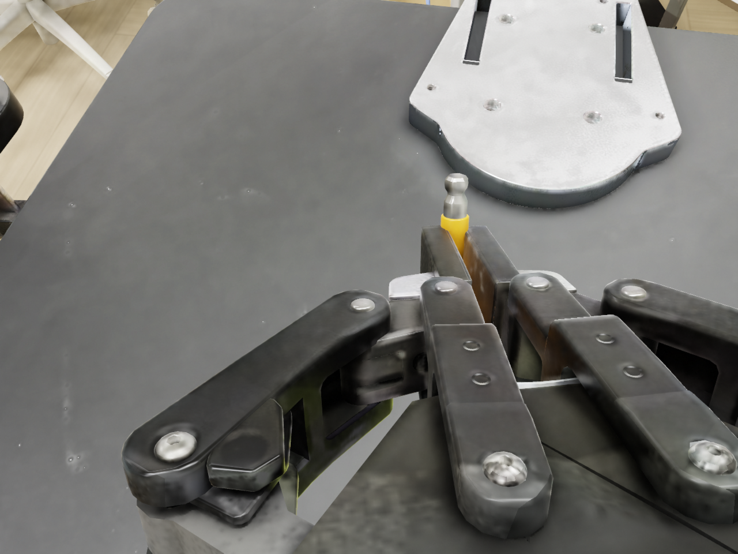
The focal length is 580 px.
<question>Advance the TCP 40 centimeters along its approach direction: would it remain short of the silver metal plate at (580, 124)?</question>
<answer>nope</answer>
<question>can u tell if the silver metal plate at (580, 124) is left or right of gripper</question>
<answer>Hmm, right.</answer>
